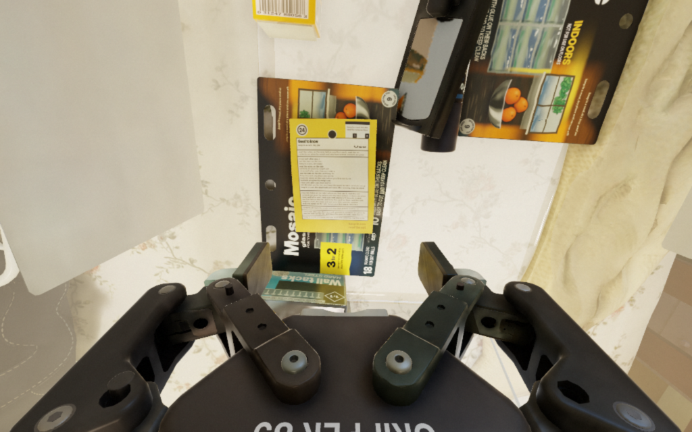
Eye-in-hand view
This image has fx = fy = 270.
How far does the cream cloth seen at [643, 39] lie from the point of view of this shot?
219 mm from the camera.
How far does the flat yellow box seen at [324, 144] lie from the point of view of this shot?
243 mm from the camera.
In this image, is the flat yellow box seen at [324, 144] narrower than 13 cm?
yes
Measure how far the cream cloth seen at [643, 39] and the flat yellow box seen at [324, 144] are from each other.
Somewhere around 277 mm.
